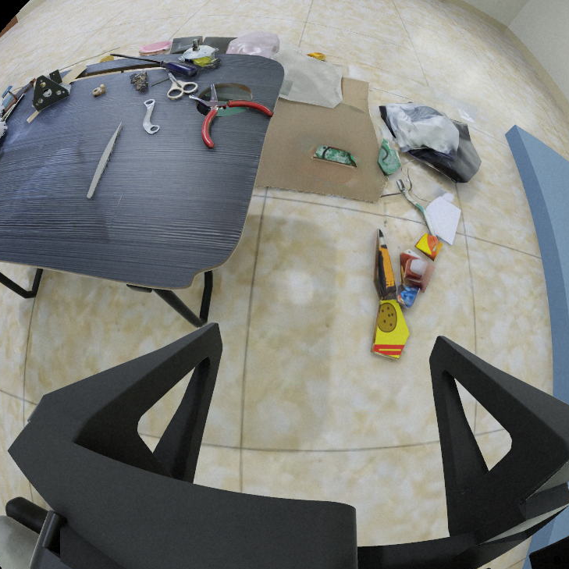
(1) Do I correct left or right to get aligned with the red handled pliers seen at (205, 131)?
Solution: left
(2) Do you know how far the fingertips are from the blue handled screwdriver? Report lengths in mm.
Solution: 424mm
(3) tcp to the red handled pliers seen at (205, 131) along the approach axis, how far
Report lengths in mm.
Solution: 243mm
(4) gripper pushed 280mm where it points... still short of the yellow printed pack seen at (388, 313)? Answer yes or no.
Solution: yes
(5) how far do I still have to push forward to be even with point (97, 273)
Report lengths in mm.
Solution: 106mm
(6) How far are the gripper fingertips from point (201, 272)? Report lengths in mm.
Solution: 184mm
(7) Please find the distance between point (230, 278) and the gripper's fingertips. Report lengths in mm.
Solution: 430mm
